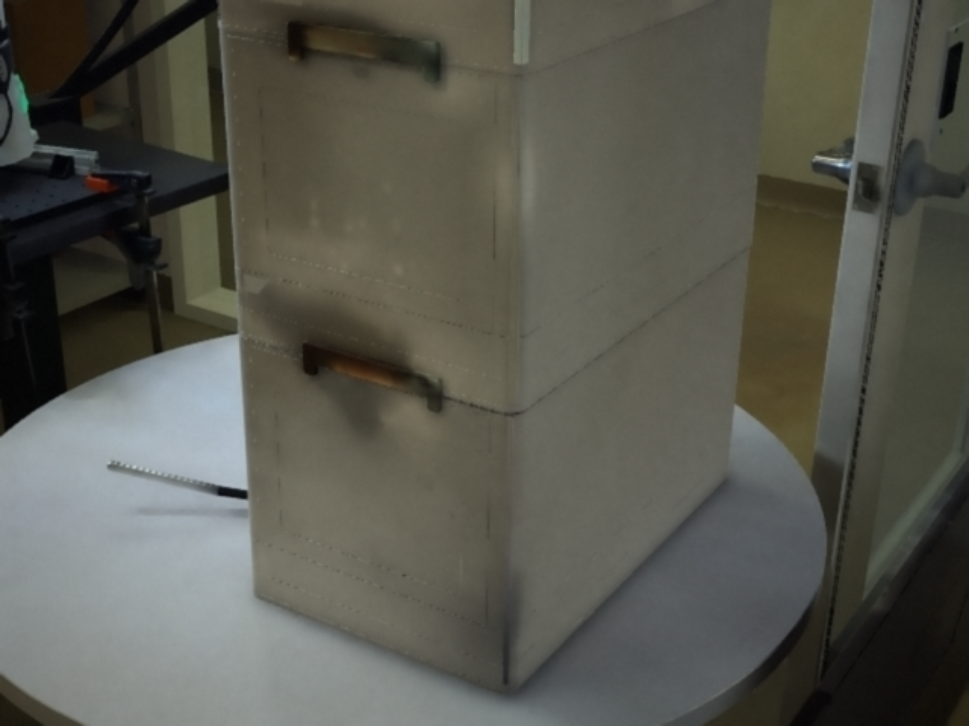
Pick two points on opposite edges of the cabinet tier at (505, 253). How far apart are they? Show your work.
True size: about 26.2 cm
Edges: (498, 74), (513, 412)
Size in the image = sqrt((513 - 498)^2 + (412 - 74)^2) = 338 px
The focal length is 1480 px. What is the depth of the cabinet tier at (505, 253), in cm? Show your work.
Distance from the camera = focal length * true size / size in the image = 1480 * 26.2 / 338 = 114.7 cm
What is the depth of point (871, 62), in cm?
164.0
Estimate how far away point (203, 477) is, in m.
1.59
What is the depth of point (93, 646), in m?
1.31
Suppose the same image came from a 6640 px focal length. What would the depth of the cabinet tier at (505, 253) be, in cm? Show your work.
Distance from the camera = focal length * true size / size in the image = 6640 * 26.2 / 338 = 514.7 cm
